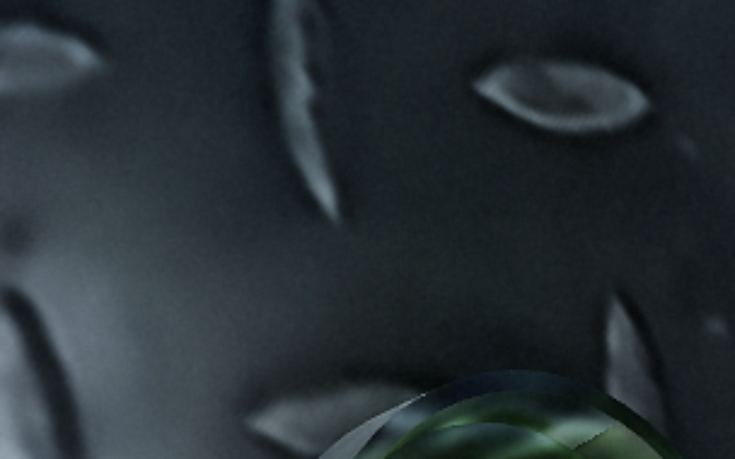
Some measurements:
- depth reading for point [64, 259]: 145 mm.
- 3D distance between point [90, 71] and point [64, 259]: 17 mm.
- point [90, 71] distance to camera: 151 mm.
- point [385, 448] depth from viewpoint: 146 mm.
- range point [388, 346] to point [201, 134]: 27 mm.
- lens-to-point [201, 134] distance: 156 mm.
- 3D distance between point [201, 346] and point [240, 361]: 4 mm.
